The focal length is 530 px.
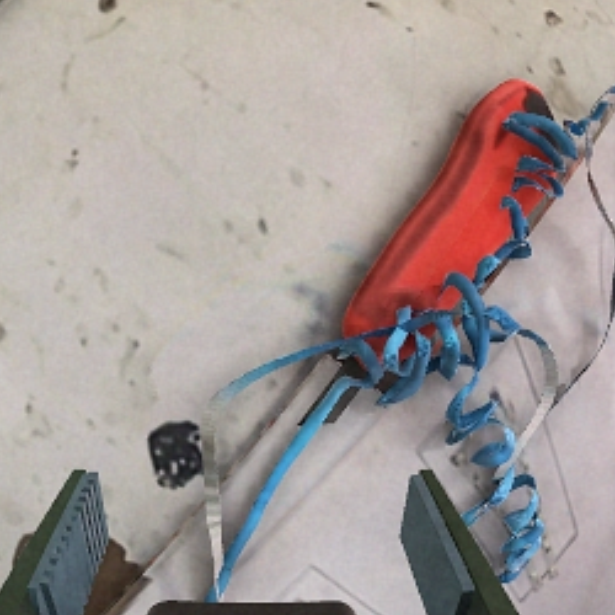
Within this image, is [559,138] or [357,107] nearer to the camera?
[559,138]

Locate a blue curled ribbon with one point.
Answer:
(473, 419)

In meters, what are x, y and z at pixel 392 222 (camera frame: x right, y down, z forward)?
(0.038, -0.037, 0.230)

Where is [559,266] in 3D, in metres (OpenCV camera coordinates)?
(0.122, -0.020, 0.237)

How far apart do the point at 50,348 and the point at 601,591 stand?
312mm

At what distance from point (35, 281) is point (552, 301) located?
234 mm

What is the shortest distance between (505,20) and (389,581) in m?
0.288

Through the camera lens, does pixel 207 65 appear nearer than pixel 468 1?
Yes

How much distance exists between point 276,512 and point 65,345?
0.114 meters

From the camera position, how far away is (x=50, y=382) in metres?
0.204

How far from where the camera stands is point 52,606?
91 mm

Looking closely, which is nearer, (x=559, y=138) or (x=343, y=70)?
(x=559, y=138)

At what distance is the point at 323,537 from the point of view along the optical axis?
0.214 m

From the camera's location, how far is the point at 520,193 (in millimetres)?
221

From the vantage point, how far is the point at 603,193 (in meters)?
0.244

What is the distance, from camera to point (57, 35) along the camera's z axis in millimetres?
208

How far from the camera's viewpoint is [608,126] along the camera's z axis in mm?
247

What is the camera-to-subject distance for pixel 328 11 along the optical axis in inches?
9.06
